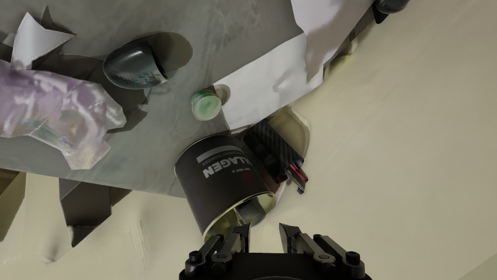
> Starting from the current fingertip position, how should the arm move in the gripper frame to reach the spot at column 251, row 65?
The fingertips will meet the spot at column 251, row 65 after a gripper-frame move of 15 mm to the left, 205 mm up and 91 mm forward.
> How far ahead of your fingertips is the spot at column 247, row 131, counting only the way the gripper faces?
Depth-wise, along the approach, the spot at column 247, row 131 lies in front of the fingers by 194 mm.
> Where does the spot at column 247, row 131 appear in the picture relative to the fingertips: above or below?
The spot at column 247, row 131 appears above the fingertips in the picture.
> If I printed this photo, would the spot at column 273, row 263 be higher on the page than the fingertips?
No.
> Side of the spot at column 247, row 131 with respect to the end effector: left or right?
To center on the spot at column 247, row 131, the arm must translate left.
